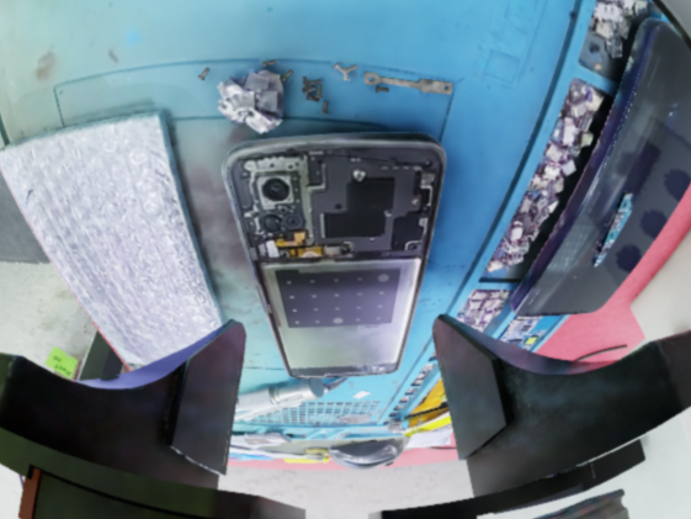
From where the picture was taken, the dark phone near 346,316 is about 6 inches away.
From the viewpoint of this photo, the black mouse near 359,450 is 15 inches away.
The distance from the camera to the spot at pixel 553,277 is 5 inches.
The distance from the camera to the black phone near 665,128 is 3 inches.
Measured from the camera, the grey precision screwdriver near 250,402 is 9 inches away.
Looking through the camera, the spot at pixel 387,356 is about 7 inches away.
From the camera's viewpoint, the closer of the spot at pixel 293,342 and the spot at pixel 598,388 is the spot at pixel 598,388.
